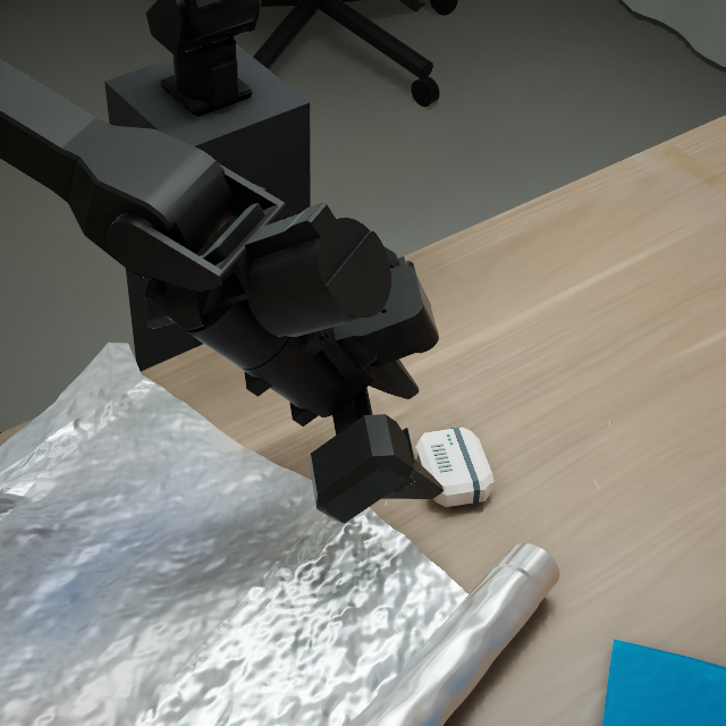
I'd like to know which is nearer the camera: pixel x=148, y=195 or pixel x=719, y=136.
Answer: Pixel x=148, y=195.
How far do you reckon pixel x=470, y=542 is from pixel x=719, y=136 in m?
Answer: About 0.551 m.
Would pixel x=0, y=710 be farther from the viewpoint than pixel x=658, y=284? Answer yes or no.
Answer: No.
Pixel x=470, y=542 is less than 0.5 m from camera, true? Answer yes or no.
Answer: No.
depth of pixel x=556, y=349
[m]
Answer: About 1.140 m.
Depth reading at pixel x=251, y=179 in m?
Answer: About 1.400 m.
